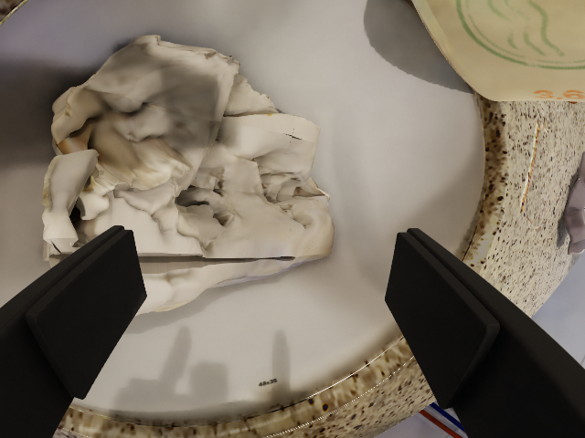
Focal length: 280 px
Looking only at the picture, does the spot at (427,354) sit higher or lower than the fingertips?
lower
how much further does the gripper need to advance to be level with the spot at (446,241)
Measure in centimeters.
14.4
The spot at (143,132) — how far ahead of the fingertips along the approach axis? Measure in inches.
5.3
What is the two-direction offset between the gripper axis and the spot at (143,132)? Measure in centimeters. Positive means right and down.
[-9.8, -3.8]
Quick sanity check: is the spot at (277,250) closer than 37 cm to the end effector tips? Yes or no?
yes
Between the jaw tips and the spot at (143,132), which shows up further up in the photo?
the spot at (143,132)
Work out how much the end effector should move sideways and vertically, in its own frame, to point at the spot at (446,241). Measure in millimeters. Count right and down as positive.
[+159, +61]
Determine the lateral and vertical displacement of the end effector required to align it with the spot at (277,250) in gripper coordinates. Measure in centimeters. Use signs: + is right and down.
[+0.2, +6.2]
